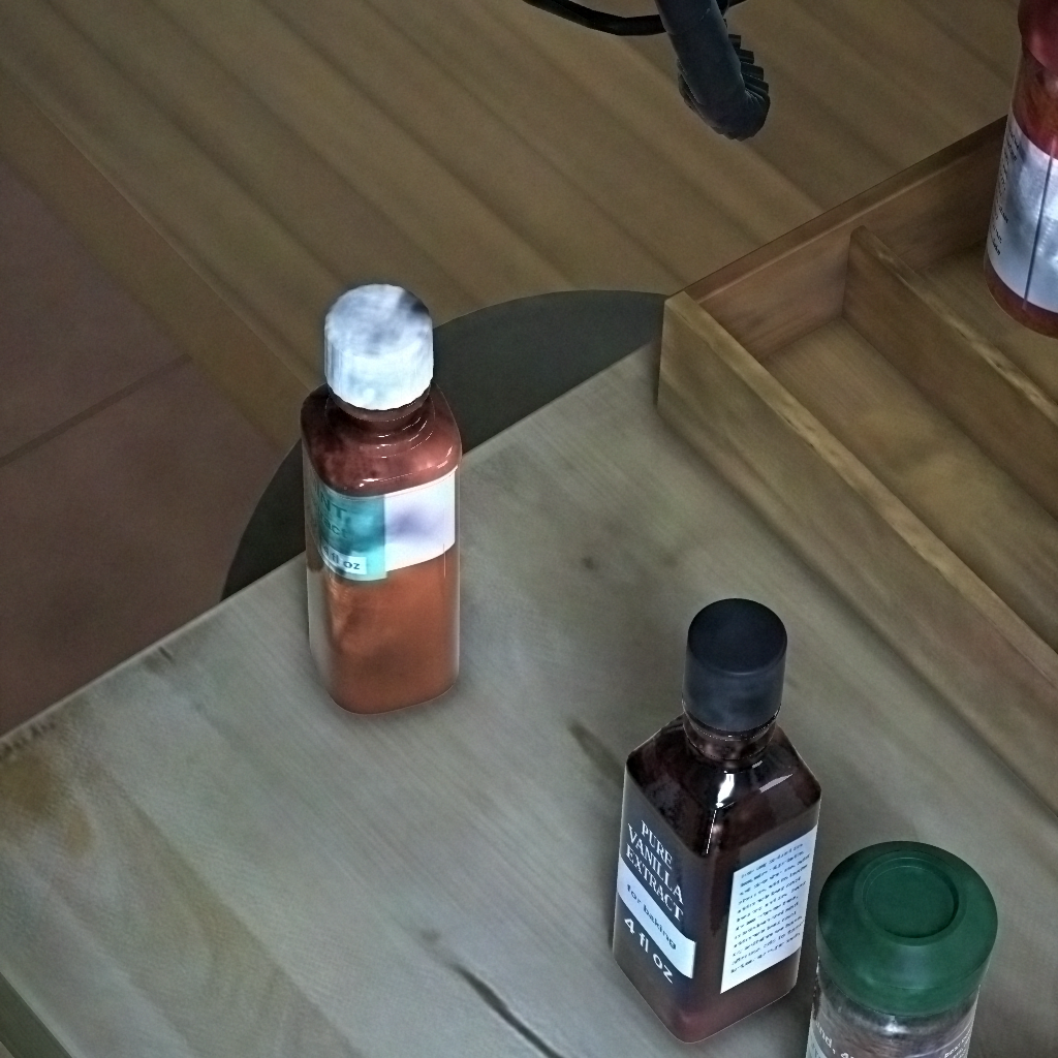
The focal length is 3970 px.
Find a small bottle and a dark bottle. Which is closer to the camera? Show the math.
Small bottle: at (406, 617), depth ≈ 109.8 cm
Dark bottle: at (744, 821), depth ≈ 99.3 cm
Compare the depths: 99.3 < 109.8
Closer to the camera: dark bottle
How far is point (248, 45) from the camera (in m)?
2.628
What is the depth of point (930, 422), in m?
1.195
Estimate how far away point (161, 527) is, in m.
2.364
